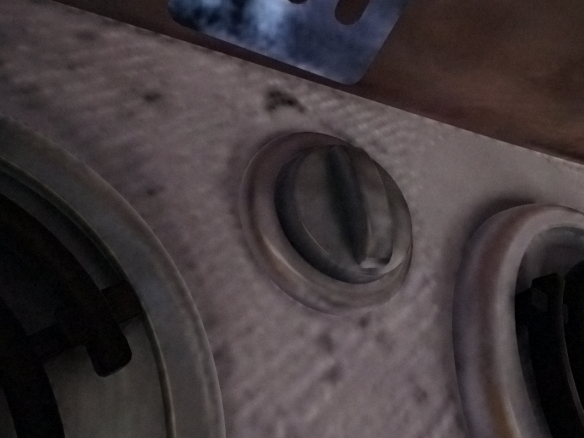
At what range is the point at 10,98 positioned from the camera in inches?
3.51

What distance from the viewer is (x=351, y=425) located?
9.6 cm

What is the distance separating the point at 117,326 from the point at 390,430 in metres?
0.069

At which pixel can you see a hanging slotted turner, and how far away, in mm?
(216, 0), 52 mm

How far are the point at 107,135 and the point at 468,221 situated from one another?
11.6 centimetres

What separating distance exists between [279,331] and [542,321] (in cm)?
7.4

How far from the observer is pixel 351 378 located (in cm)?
10.0

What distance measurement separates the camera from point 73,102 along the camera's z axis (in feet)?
0.314

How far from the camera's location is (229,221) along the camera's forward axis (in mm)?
102

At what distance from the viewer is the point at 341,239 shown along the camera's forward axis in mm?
101

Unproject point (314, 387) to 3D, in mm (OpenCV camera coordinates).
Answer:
(5, 37, 95)

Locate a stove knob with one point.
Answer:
(375,225)

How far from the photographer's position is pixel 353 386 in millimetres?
100

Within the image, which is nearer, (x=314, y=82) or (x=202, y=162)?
(x=202, y=162)

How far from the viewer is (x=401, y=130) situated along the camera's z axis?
150mm

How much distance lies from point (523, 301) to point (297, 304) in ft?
0.230

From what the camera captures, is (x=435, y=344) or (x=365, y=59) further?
(x=435, y=344)

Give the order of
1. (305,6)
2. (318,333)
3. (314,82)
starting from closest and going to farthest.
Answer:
(305,6), (318,333), (314,82)

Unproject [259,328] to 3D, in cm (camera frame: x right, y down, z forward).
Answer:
(-0.7, 2.4, 9.5)
